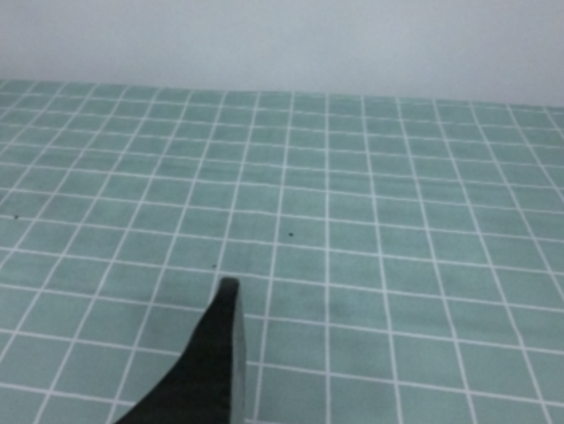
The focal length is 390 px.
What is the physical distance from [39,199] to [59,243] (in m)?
0.07

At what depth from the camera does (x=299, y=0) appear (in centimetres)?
49.4

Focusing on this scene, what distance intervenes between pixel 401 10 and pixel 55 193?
1.471ft

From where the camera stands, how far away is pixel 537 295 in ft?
1.12

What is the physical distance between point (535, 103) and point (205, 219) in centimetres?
47.9

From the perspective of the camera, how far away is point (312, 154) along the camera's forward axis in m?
0.47

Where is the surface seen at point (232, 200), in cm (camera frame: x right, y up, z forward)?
(-5.4, 1.0, 40.1)

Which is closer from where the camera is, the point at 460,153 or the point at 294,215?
the point at 294,215

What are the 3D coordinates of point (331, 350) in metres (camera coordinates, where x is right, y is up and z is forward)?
(0.034, -0.103, 0.289)

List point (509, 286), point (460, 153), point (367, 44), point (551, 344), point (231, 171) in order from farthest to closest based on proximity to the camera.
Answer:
1. point (367, 44)
2. point (460, 153)
3. point (231, 171)
4. point (509, 286)
5. point (551, 344)

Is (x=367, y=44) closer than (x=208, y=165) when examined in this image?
No

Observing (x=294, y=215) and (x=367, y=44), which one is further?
(x=367, y=44)

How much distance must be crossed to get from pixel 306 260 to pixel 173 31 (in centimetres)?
36.7

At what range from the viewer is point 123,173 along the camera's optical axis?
418mm

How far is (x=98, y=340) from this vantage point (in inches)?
10.95

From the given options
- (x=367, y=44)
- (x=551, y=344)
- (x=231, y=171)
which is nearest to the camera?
(x=551, y=344)

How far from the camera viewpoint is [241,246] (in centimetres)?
35.7

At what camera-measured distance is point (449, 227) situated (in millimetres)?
394

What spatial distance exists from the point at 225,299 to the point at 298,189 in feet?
1.05

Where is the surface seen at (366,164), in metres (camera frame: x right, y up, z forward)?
(0.091, 0.052, 0.460)

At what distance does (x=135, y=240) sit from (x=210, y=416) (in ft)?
1.05

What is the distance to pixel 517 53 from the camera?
531 millimetres

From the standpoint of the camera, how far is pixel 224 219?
0.38 meters
